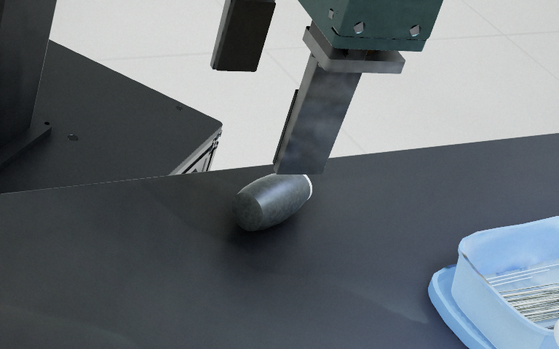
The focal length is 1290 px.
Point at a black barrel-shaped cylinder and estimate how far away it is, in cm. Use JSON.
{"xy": [273, 206], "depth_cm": 68.9}
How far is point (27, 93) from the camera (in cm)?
145.8
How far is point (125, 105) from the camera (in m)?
1.630
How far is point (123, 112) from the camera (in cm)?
161.6
